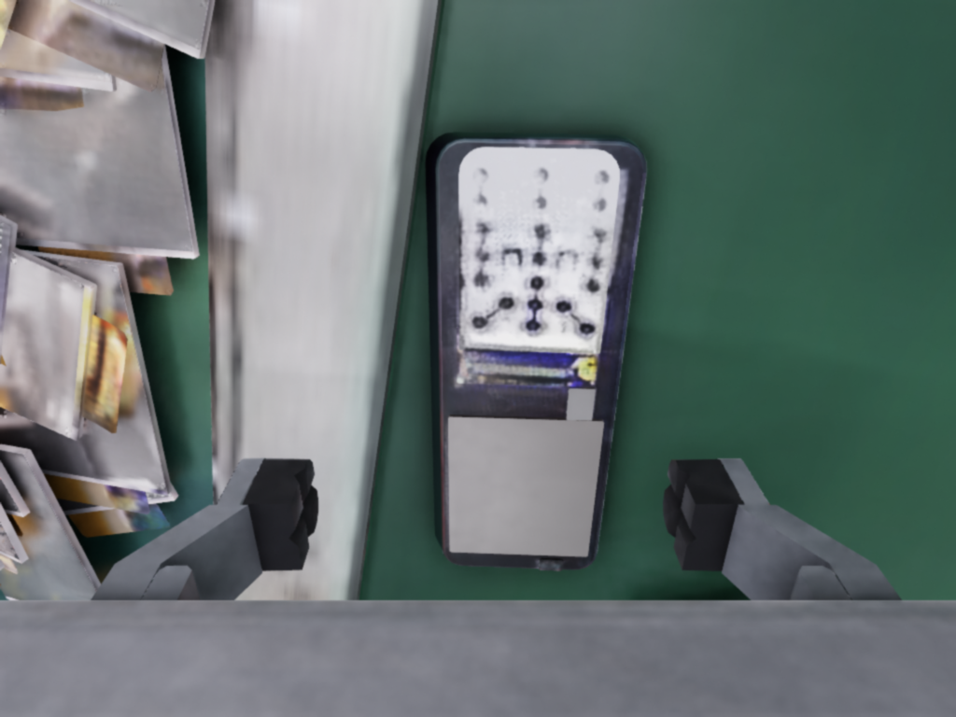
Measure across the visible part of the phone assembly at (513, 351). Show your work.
Real size ≈ 5.0 cm
Endpoints: (430, 350), (623, 353)
Apparent size = √((623 - 430)² + (353 - 350)²) = 193 px
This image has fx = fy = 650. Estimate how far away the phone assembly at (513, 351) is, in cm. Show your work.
Distance from the camera = focal length · real size / apparent size = 650 · 5.0 / 193 = 16.8 cm
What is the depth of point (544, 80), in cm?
14.7
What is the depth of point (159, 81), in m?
0.134
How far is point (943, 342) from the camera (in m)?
0.173
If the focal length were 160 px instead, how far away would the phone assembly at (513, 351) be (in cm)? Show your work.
Distance from the camera = focal length · real size / apparent size = 160 · 5.0 / 193 = 4.1 cm
